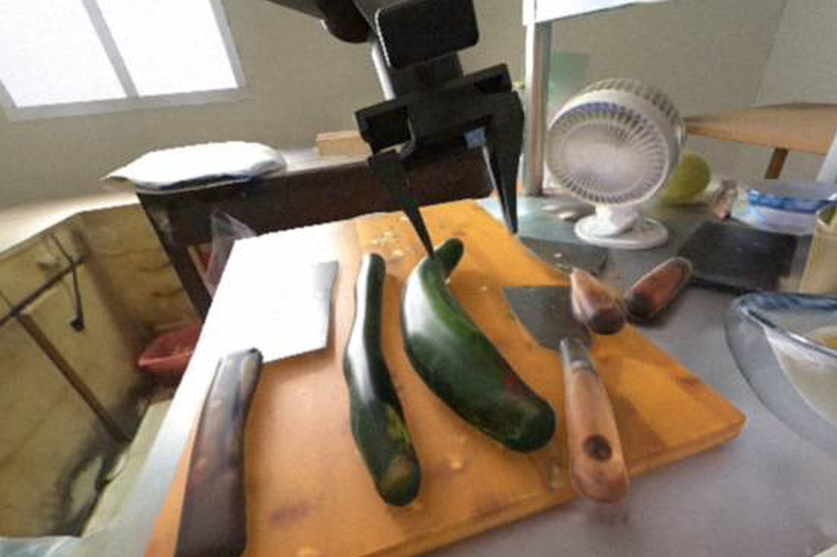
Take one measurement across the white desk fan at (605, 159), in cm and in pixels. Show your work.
Physical size: about 14.9 cm
Edge pixels: (544, 148), (674, 173)
Apparent size = sqrt((674 - 544)^2 + (173 - 148)^2) = 132 px
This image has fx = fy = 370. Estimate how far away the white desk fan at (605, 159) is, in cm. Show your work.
Depth = focal length * physical size / apparent size = 370 * 14.9 / 132 = 41.8 cm
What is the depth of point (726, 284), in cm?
36.9
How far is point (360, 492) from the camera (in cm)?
20.2
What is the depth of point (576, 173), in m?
0.471
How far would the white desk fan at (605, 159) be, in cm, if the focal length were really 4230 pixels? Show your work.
Depth = focal length * physical size / apparent size = 4230 * 14.9 / 132 = 477.5 cm
